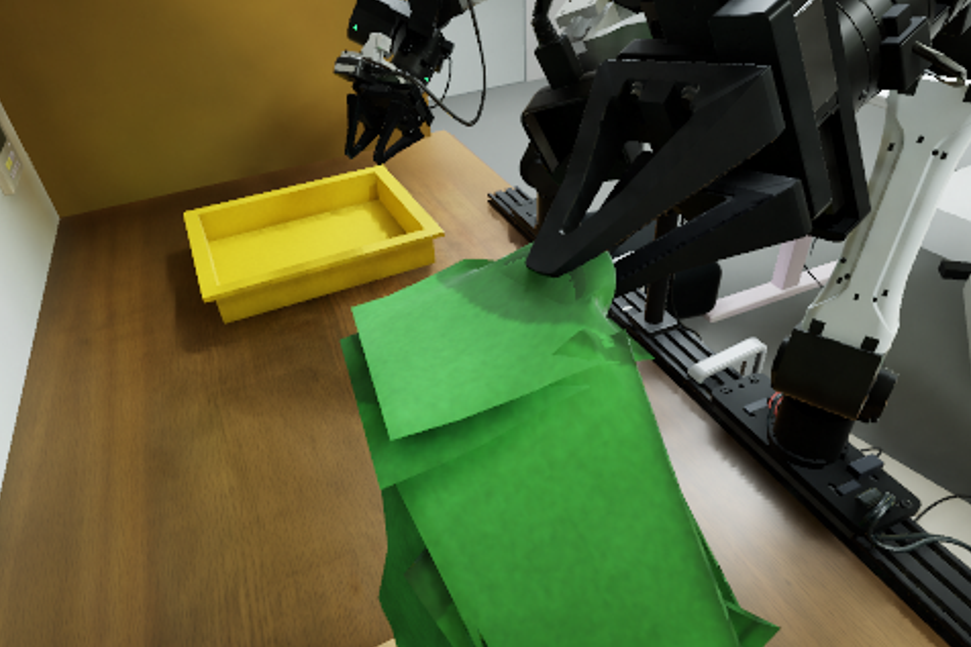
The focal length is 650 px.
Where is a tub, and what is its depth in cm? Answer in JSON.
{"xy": [307, 243], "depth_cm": 108.5}
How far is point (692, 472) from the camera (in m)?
0.659
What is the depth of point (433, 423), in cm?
17.0
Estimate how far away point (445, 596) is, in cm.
16.7
